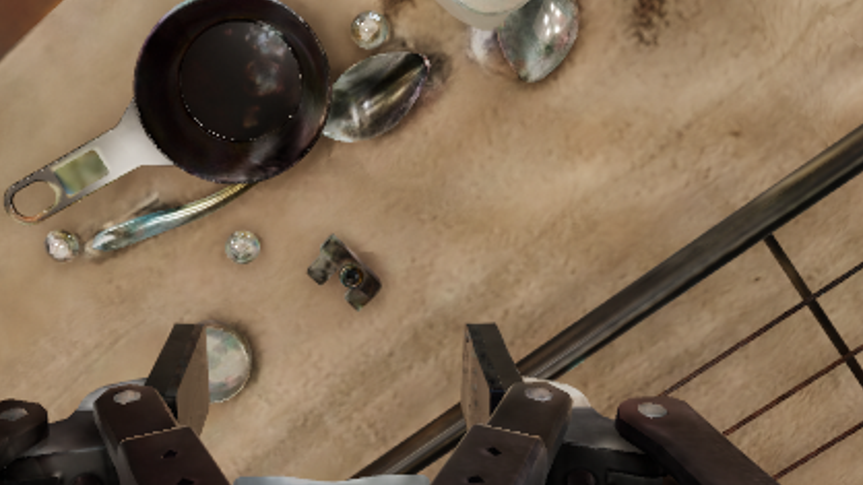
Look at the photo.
If I wanted my jaws lined up with the dark measuring scoop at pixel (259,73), how far would I slide sideways?
Answer: Left: 4.0 centimetres
Find: distance between gripper tips and the spot at pixel (120,232).
Answer: 28.6 centimetres
Test item: indicate whether the spot at pixel (164,308) is located left or right of the gripper.
Answer: Left
How much farther forward along the gripper's pointing direction is the dark measuring scoop than the fingertips?
Answer: 25.9 centimetres
